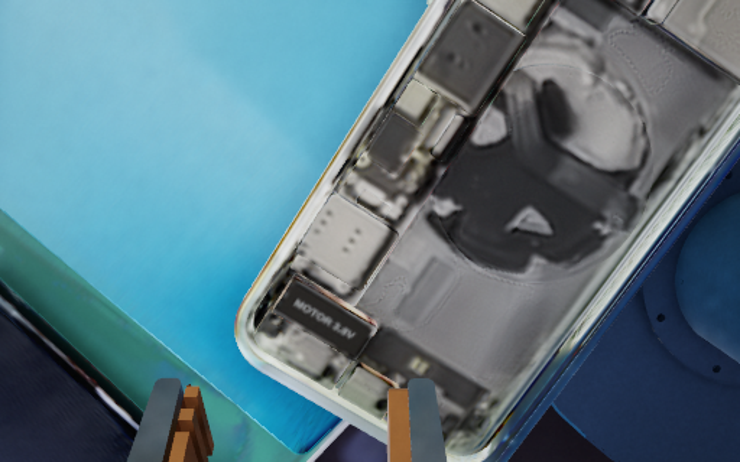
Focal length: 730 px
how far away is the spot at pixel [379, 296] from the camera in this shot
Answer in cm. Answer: 16.8 centimetres.
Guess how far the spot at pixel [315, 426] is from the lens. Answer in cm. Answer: Its depth is about 17.8 centimetres.
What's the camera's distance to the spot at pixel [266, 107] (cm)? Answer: 16.0 centimetres or so.
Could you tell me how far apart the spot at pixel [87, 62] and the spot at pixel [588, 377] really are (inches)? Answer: Roughly 28.6 inches.
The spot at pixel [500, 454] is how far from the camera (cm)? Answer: It's roughly 17.2 centimetres from the lens.
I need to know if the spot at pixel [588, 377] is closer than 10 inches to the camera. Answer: Nope.
